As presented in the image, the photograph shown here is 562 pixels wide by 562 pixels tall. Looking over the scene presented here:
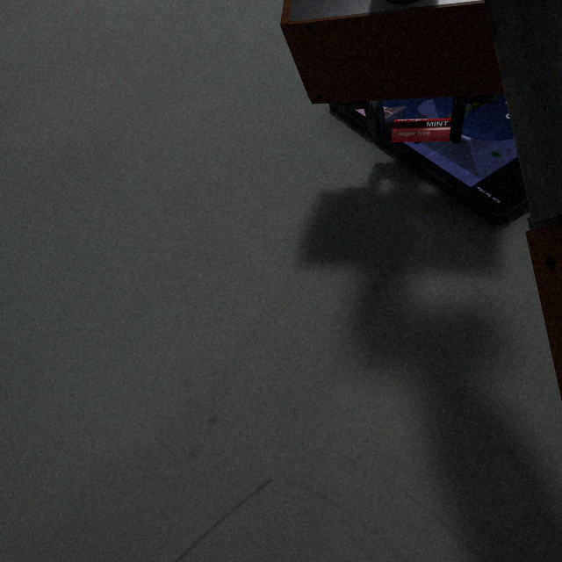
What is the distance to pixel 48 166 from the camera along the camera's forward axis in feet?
2.042

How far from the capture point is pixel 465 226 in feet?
1.382

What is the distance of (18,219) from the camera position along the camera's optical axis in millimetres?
570

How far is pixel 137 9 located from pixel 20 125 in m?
0.325

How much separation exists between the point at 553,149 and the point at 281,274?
0.985ft

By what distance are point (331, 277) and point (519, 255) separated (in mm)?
153

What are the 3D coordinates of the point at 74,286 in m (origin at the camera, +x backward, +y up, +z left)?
(-0.483, -0.006, 0.206)

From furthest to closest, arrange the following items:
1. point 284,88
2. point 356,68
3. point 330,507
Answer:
point 284,88, point 356,68, point 330,507

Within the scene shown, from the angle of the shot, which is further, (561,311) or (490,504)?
(490,504)

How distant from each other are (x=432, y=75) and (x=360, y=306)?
0.180 meters

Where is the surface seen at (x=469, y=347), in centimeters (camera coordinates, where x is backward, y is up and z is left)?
(-35.6, -4.9, -13.8)

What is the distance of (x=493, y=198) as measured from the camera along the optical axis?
41.8 cm

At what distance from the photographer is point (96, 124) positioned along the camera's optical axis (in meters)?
0.658

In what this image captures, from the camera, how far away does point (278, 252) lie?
0.451 meters

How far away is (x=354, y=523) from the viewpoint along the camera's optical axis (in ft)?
0.998

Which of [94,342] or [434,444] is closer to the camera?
[434,444]

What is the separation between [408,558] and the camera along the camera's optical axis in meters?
0.287
